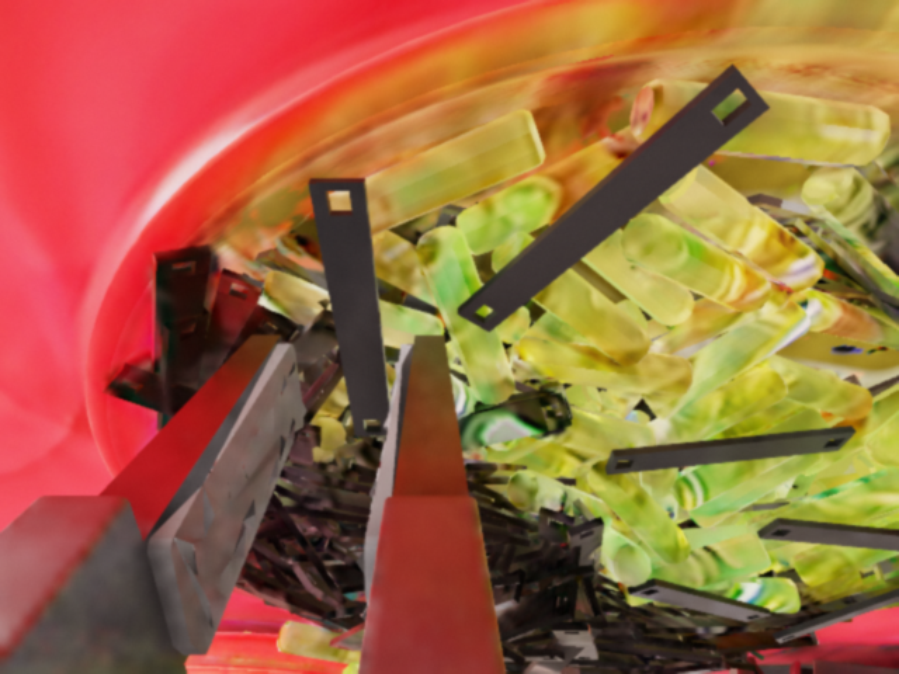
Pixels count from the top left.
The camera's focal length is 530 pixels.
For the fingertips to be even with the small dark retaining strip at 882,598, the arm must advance twenty-five millimetres.
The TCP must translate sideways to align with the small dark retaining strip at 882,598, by one hundred twenty-nine millimetres right.
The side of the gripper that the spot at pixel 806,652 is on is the right.
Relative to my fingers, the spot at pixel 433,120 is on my right.
